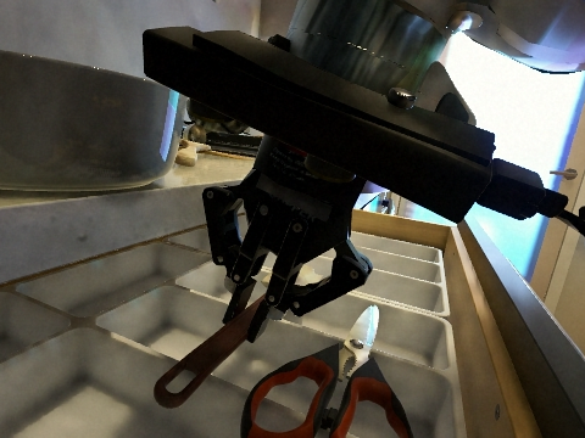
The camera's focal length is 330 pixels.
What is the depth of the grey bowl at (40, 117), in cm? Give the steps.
Real size: about 7.1 cm
Edges: (23, 190), (42, 57)
Size in the image = sqrt((42 - 23)^2 + (190 - 57)^2) = 134 px
Distance = focal length * real size / size in the image = 330 * 7.1 / 134 = 17.5 cm
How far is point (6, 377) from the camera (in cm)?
21.3
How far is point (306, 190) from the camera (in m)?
0.193
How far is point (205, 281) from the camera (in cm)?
40.4
